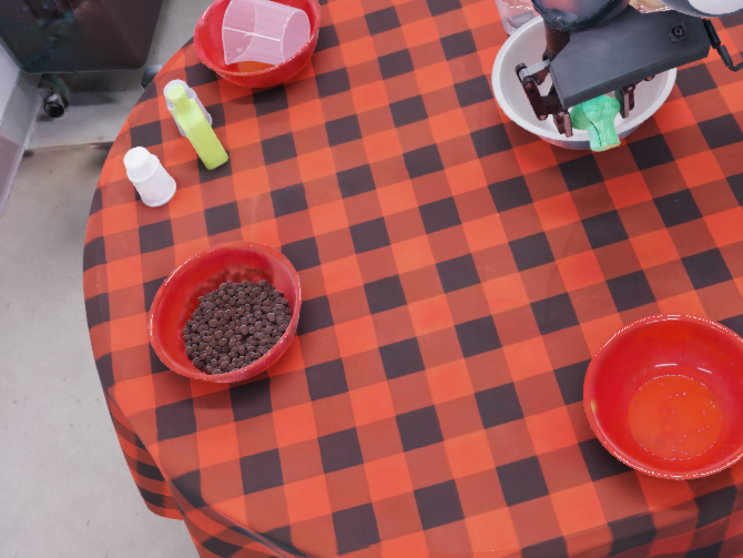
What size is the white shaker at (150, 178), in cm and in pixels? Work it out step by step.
Actual span ≈ 7.7 cm
Opposite edges: (131, 149), (166, 202)
Span in the image = √((166 - 131)² + (202 - 149)²) = 64 px
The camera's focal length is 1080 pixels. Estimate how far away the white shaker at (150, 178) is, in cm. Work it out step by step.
Depth = focal length · actual span / span in the image = 1080 · 7.7 / 64 = 129.9 cm
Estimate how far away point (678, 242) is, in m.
1.10
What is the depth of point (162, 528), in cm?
184.6
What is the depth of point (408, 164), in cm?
122.8
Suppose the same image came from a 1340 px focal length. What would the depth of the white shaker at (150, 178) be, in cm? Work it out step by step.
Depth = focal length · actual span / span in the image = 1340 · 7.7 / 64 = 161.2 cm
